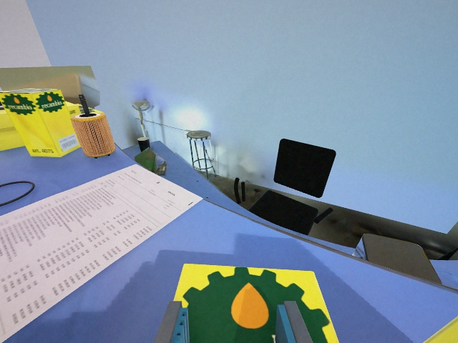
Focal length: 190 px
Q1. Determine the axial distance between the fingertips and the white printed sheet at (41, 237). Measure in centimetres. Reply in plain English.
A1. The gripper's remaining advance to be level with the white printed sheet at (41, 237) is 14.1 cm.

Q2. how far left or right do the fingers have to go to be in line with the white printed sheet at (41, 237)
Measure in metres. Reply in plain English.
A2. The lateral move that lines the hand up with the white printed sheet at (41, 237) is 0.240 m left.

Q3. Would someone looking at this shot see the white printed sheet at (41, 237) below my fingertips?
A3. No.

